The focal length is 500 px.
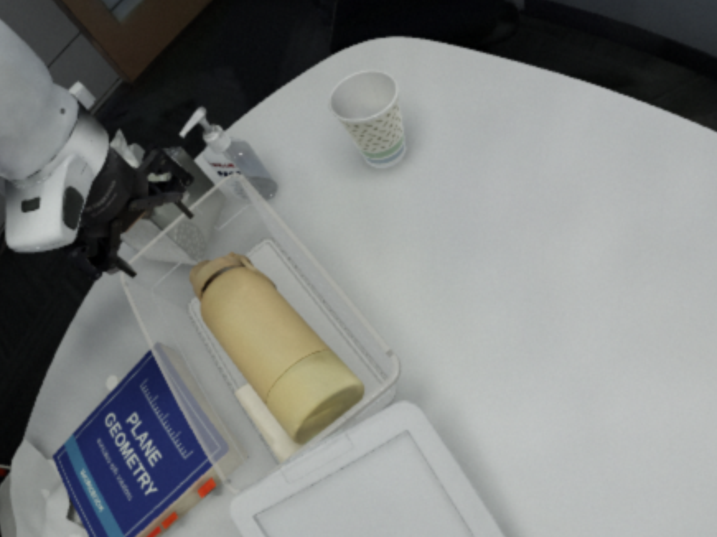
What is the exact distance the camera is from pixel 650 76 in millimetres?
1458

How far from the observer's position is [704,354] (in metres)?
0.451

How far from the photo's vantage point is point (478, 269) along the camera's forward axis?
571 millimetres

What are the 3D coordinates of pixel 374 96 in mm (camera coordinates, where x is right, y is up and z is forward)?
(24, 227, 636)

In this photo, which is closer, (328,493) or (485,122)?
(328,493)

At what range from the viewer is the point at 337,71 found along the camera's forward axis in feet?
2.583

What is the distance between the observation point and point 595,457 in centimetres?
44.5

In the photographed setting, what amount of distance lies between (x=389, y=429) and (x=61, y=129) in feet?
1.154

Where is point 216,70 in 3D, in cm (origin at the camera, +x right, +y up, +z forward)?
(-63.5, 91.2, 210.6)

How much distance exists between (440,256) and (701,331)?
0.320 m

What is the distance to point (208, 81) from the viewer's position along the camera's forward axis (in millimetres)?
2083

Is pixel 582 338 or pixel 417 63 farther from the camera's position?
pixel 417 63

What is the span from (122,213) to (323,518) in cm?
34.1

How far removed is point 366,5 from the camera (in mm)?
1154

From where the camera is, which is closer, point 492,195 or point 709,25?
point 492,195

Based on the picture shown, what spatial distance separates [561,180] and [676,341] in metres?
0.242

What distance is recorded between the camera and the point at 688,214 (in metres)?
0.520
